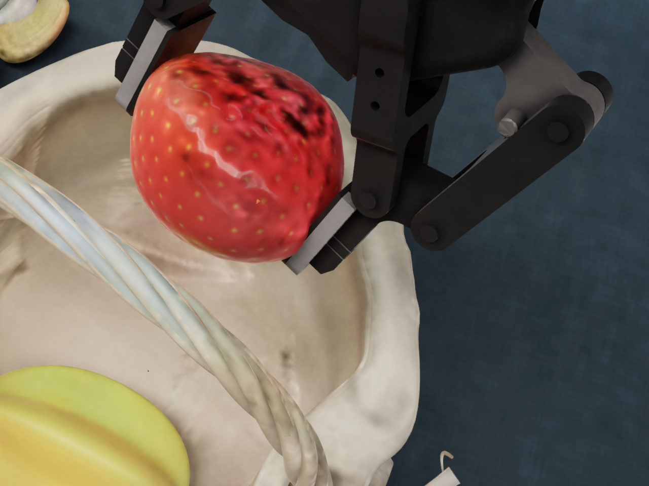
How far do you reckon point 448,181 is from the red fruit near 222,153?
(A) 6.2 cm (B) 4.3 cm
(A) 6.2 cm
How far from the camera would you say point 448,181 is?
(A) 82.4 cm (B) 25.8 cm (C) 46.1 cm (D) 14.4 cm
(B) 25.8 cm
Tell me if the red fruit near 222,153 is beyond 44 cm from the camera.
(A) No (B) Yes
(A) No
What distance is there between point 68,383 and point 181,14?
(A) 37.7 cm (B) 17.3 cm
(B) 17.3 cm
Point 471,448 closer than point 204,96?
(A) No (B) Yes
(A) No
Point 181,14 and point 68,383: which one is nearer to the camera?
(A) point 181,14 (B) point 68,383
(A) point 181,14
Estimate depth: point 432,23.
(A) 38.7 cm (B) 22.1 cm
(B) 22.1 cm
